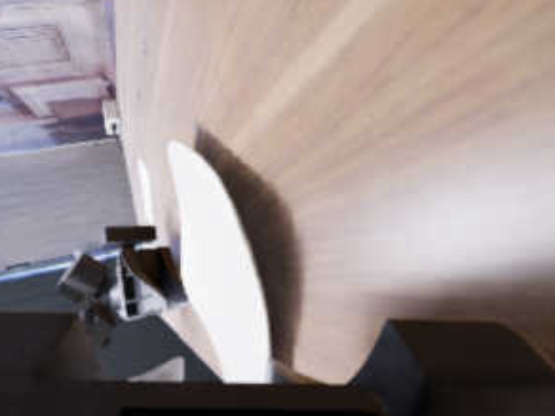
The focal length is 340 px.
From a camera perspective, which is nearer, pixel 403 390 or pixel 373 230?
pixel 403 390

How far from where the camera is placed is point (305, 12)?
0.142 m

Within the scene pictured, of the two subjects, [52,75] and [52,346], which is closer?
[52,346]

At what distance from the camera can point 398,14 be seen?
10.5cm

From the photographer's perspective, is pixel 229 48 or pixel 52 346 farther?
pixel 229 48

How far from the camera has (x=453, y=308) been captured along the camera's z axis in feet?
0.365

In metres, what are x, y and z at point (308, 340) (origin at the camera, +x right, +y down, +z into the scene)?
(0.015, 0.074, 0.197)

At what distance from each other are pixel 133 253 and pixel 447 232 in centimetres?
46.8

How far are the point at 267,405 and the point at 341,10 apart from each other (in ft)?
0.429

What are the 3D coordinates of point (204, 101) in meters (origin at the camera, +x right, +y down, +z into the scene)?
(-0.065, -0.092, 0.278)

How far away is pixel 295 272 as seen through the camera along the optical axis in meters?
0.195

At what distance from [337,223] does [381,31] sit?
2.99 inches

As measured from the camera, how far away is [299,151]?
6.56 inches

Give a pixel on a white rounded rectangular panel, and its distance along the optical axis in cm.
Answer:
(225,318), 33.0 cm

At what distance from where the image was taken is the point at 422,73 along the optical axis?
0.103m

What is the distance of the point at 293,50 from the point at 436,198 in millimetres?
93

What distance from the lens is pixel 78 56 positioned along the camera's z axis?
2.705 feet

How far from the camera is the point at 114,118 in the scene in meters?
1.055
